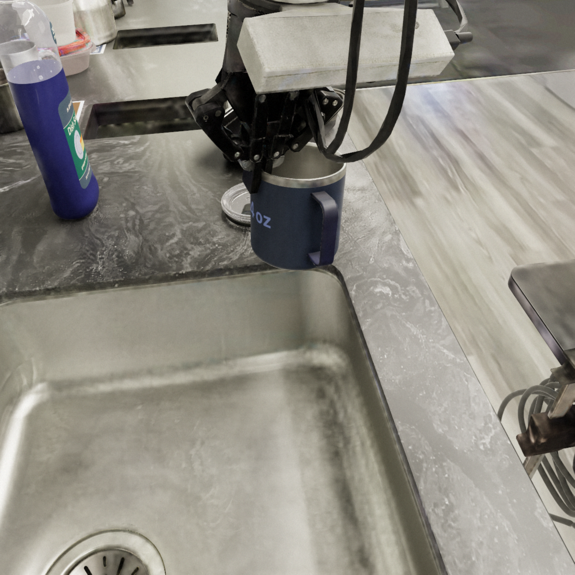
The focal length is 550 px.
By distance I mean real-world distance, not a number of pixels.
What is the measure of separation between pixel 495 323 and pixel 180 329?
53.56 inches

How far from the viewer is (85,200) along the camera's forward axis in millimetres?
681

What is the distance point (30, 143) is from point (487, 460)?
0.567 m

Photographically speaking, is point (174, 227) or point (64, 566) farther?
point (174, 227)

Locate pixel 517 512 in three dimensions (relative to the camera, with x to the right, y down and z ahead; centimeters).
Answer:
(16.4, 16.1, 39.1)

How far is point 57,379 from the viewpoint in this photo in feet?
2.176

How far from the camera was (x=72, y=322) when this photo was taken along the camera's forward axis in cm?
62.8

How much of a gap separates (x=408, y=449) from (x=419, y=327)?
139 millimetres

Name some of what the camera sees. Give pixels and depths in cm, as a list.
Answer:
- blue dish soap bottle (37,103): 58.9 cm

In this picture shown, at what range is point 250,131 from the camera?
0.443 m

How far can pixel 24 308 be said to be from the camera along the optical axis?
2.004ft

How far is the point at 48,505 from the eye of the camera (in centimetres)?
55.8

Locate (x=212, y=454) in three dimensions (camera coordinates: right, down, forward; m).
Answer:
(-0.082, 0.182, 0.598)

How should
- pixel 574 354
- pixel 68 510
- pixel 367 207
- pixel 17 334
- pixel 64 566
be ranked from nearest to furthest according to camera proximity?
pixel 574 354
pixel 64 566
pixel 68 510
pixel 17 334
pixel 367 207

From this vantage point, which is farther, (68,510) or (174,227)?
(174,227)

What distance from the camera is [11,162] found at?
2.681ft

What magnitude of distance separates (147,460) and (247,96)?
15.62 inches

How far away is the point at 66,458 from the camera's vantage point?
0.599 m
